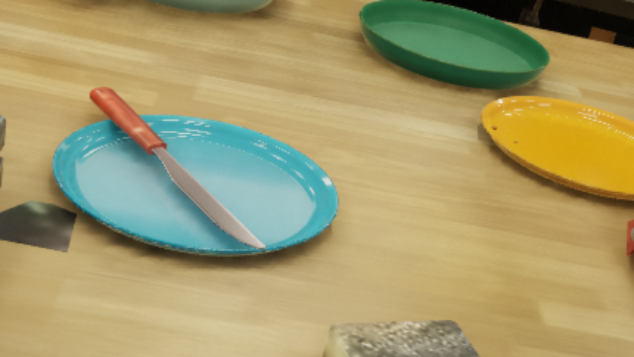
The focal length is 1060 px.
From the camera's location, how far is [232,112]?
78.8cm

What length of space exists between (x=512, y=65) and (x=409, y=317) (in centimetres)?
49.1

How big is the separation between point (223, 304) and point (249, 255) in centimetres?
5.6

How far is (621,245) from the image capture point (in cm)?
71.9

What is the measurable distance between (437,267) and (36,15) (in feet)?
1.425

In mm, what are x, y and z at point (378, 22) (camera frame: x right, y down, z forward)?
(60, -153, 1048)

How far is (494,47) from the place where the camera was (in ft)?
3.468

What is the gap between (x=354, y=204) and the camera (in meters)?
0.694

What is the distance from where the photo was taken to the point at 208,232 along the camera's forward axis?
2.031 ft

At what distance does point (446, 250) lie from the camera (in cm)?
66.3

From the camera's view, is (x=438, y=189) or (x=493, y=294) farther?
(x=438, y=189)

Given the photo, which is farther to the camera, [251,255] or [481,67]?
[481,67]

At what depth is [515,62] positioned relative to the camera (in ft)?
3.372

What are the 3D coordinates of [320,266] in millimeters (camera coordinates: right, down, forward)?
(2, 51, 615)

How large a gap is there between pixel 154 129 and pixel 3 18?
0.223 metres

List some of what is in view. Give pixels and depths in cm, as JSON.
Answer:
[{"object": "yellow plate", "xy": [552, 148], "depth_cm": 84.7}, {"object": "green plate", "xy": [434, 30], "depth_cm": 106.9}]

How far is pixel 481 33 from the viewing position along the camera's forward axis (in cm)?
108.0

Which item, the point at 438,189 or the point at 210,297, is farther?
the point at 438,189
